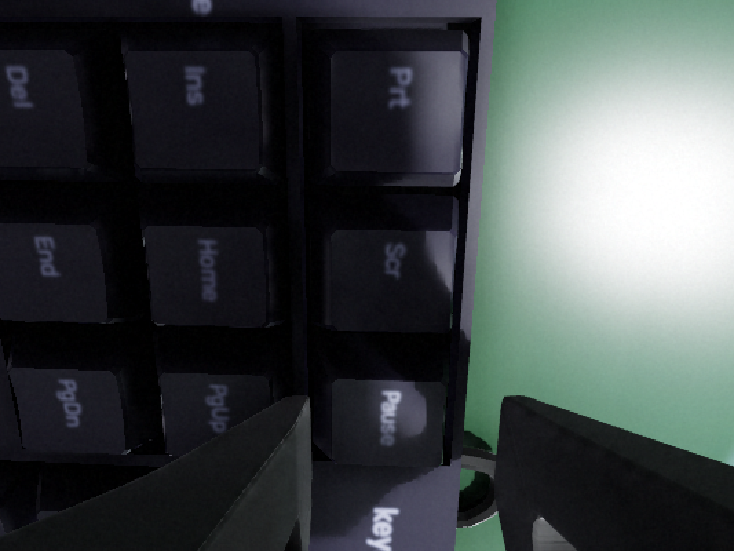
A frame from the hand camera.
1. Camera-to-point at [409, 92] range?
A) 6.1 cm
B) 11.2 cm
A
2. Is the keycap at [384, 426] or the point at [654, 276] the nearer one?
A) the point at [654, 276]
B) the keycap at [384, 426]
B
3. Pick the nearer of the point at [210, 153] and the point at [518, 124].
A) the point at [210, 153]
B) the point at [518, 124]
A
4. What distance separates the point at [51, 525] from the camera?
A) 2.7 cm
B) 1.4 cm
A
